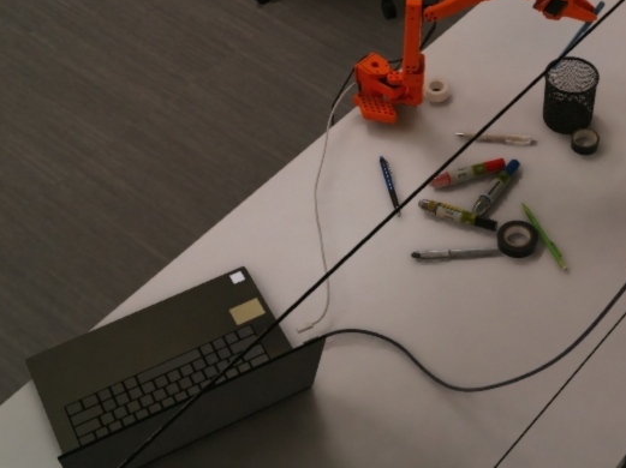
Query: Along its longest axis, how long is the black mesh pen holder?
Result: 13 centimeters
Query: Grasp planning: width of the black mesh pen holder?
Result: 8 centimeters
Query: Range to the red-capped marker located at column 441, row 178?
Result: 197 centimeters
